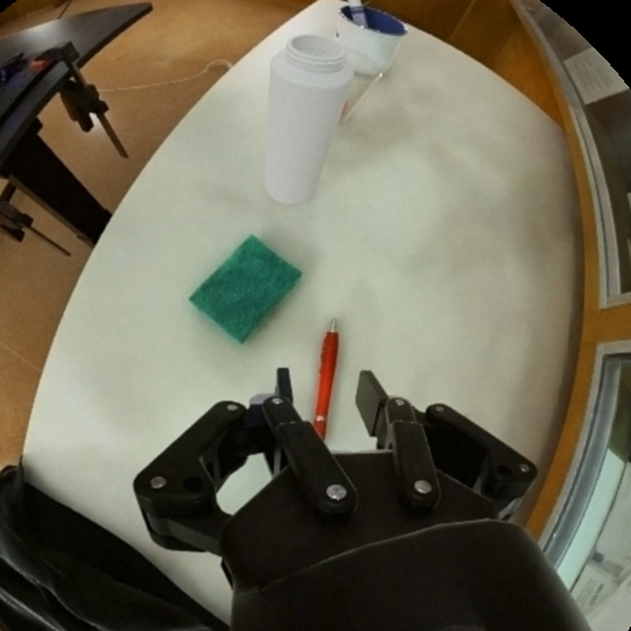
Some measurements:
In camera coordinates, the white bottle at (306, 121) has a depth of 17.9 centimeters.
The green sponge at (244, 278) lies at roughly 25.0 centimeters from the camera.
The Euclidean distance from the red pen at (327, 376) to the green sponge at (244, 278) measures 10.8 centimeters.
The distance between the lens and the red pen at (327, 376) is 25.7 centimeters.
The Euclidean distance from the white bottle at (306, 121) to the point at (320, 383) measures 20.6 centimeters.
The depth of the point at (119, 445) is 22.1 centimeters.
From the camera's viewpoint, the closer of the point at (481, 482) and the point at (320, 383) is the point at (481, 482).
